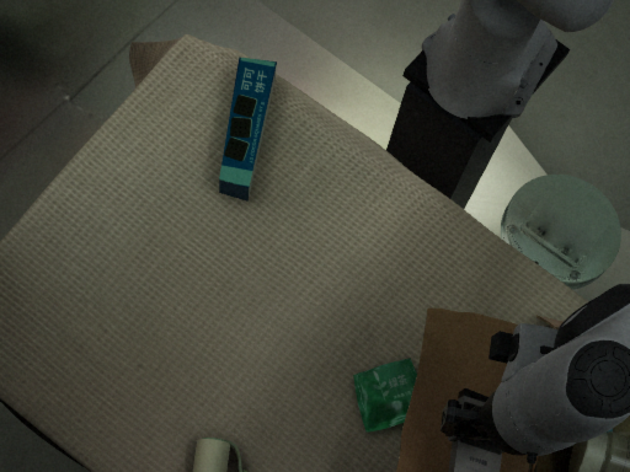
| the green lint roller seen at <218, 454> camera depth (m) | 1.49 |
| the spot at <183, 418> depth from viewpoint (m) | 1.54 |
| depth reading for the spot at <231, 311> (m) | 1.60 |
| farther target (the spot at <447, 188>, the spot at <521, 35>) | spot at <447, 188> |
| the spot at <416, 133> depth estimate (m) | 1.85 |
| the spot at <416, 133> / the green lint roller seen at <218, 454> distance (m) | 0.65 |
| the spot at <175, 140> depth from viewpoint (m) | 1.69 |
